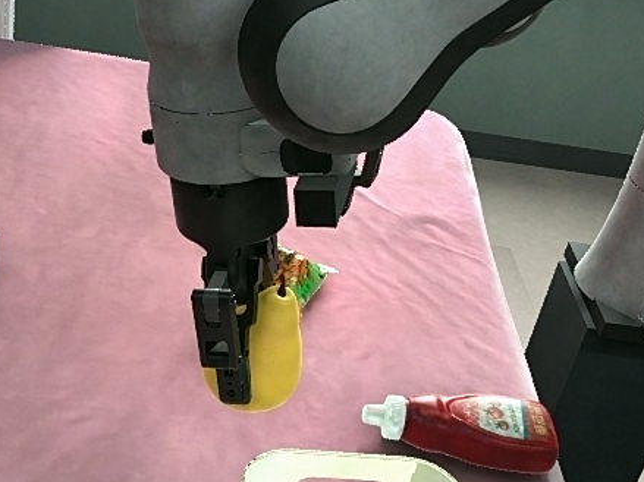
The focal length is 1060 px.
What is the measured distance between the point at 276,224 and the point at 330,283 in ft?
1.581

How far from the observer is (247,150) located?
633mm

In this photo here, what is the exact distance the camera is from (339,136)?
1.742ft

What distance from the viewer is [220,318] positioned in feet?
2.169

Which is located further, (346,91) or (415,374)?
(415,374)

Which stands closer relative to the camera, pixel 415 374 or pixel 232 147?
pixel 232 147

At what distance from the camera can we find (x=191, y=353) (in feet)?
3.303

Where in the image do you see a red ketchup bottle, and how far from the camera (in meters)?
(520, 432), 0.937 meters

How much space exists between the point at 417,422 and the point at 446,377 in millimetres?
131

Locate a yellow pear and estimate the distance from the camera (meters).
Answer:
(280,324), 0.714 meters

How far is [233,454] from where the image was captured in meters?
0.900

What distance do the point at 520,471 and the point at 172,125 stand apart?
19.15 inches

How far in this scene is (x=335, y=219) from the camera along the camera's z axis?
2.097 feet

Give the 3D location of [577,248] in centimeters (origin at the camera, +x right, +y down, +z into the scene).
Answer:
(31.1, 0.9, 129.6)

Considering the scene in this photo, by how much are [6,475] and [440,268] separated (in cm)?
57.4

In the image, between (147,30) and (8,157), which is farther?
(8,157)

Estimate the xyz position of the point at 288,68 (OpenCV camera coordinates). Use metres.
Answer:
(-0.016, -0.083, 0.513)

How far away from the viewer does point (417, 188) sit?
1.392 m

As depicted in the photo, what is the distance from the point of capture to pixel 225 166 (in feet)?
2.092
